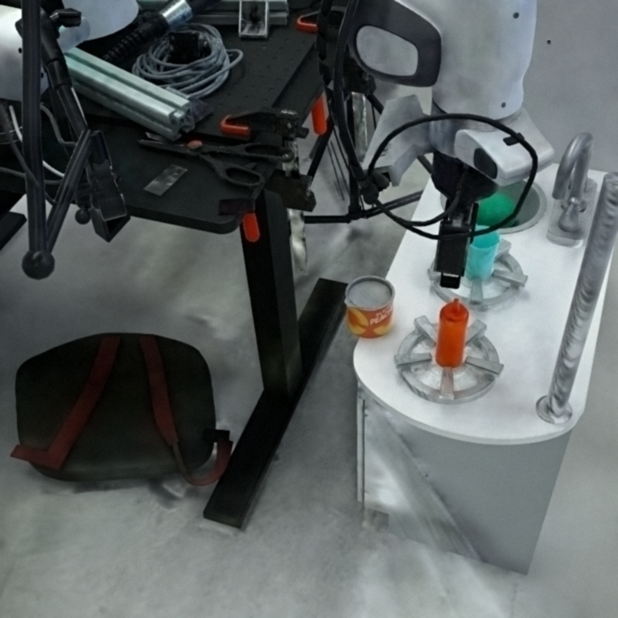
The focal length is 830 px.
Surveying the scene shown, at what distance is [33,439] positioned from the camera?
59.07 inches

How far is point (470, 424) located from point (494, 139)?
1.250ft

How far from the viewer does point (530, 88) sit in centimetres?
130.1

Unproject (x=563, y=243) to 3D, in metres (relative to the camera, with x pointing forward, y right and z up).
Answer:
(1.235, 0.378, 0.097)

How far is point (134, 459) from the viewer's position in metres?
1.464

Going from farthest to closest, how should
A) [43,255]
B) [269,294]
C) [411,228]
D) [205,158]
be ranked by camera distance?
[269,294] > [205,158] > [411,228] > [43,255]

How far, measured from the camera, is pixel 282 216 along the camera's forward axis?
1.310m

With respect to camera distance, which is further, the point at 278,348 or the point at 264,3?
the point at 278,348

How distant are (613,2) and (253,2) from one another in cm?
50.5

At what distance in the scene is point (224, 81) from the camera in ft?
3.613

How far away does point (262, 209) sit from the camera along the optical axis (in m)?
1.231

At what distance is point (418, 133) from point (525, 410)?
1.274 ft

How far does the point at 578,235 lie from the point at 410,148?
1.632 feet

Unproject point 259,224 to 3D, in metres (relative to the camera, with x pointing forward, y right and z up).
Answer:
(1.255, -0.075, 0.128)

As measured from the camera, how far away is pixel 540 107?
1.319 meters

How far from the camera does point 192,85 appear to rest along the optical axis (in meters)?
1.066

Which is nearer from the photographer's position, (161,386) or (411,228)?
(411,228)
